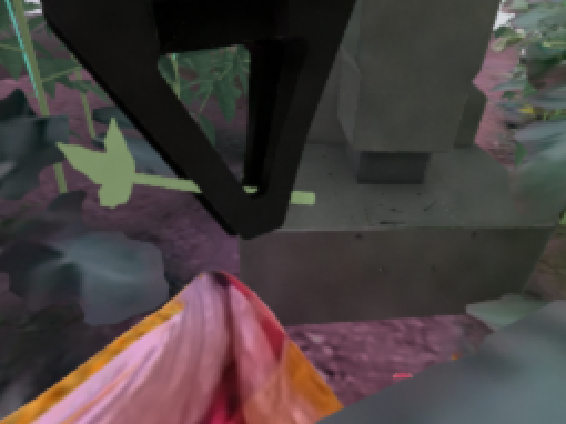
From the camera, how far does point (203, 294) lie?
0.999 feet

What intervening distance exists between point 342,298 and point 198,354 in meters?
0.317

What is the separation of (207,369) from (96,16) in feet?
0.882

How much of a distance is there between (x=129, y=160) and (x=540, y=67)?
655 millimetres

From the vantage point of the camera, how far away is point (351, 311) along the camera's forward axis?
56.4cm

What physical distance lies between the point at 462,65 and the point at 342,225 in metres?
0.278

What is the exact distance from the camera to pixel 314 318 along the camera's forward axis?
569 mm

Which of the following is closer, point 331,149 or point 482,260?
point 482,260

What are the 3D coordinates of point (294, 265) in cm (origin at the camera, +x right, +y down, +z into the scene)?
(2.7, 6.9, 50.4)

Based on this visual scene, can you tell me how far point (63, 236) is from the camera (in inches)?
15.87

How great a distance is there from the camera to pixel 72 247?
1.296ft

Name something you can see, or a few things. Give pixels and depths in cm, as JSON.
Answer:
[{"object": "small green side shoot", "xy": [114, 194], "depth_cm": 11.0}, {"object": "green tomato plant", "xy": [547, 176], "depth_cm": 20.6}]

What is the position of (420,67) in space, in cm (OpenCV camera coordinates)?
(19.6, -20.1, 44.9)

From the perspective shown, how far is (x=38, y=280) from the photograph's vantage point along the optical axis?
37.1cm

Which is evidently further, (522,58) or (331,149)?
(522,58)

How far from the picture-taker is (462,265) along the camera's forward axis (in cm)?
51.5

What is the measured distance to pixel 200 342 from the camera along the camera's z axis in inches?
10.80
